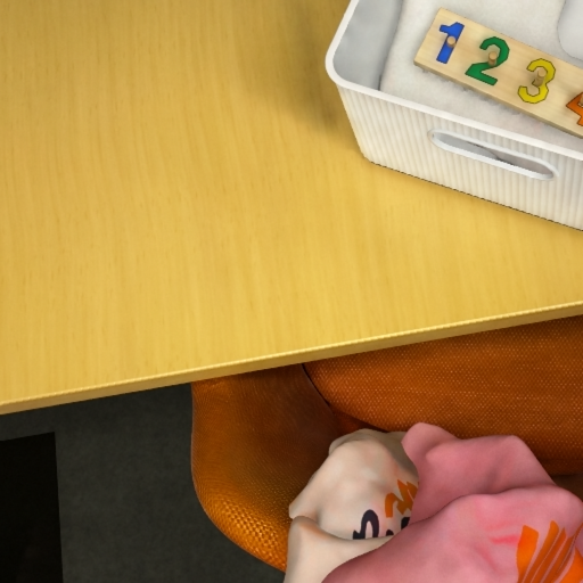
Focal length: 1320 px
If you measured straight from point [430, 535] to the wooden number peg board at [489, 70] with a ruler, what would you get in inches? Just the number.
17

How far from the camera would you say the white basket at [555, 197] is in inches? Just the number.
43

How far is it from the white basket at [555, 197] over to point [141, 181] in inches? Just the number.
15

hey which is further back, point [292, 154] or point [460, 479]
point [292, 154]

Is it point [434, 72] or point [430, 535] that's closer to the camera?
point [430, 535]

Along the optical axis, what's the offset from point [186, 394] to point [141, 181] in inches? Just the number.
-28

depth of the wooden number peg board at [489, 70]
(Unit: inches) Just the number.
44

